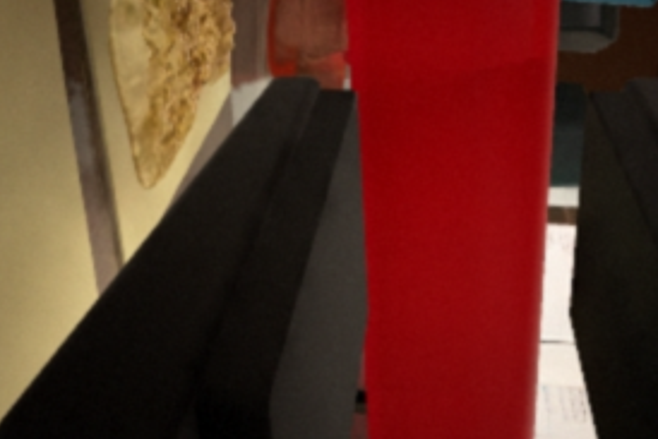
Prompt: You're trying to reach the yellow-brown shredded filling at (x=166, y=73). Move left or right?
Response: left

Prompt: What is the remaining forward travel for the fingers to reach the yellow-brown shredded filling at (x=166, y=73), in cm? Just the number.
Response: 31.1

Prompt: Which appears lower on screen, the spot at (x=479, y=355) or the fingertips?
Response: the spot at (x=479, y=355)

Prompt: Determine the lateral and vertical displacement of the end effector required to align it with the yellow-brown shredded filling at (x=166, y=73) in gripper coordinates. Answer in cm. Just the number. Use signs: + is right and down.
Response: (-12.9, 8.4)

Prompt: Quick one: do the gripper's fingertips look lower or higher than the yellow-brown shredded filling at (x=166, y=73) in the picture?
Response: lower

